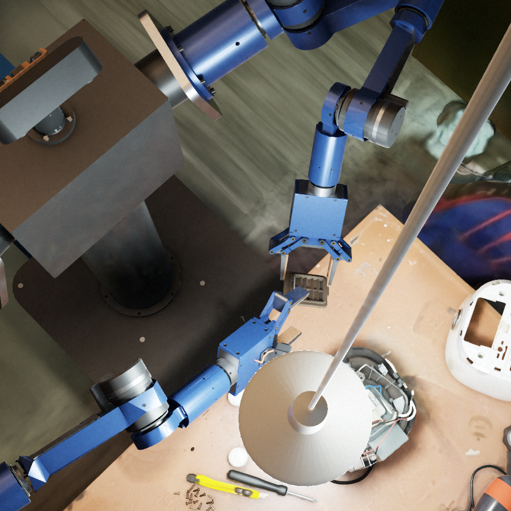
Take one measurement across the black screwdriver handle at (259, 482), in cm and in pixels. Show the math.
Physical size ≈ 11.8 cm
Opposite edges: (227, 473), (286, 491)
Size in the image = √((286 - 227)² + (491 - 473)²) = 62 px
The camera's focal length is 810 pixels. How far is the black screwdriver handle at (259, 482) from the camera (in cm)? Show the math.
Depth = focal length · physical size / size in the image = 810 · 11.8 / 62 = 154.2 cm
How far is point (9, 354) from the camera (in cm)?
226.0
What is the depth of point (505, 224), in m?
2.315
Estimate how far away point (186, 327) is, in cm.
194.1
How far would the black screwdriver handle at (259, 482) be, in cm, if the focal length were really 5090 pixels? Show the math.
Depth = focal length · physical size / size in the image = 5090 · 11.8 / 62 = 968.7 cm
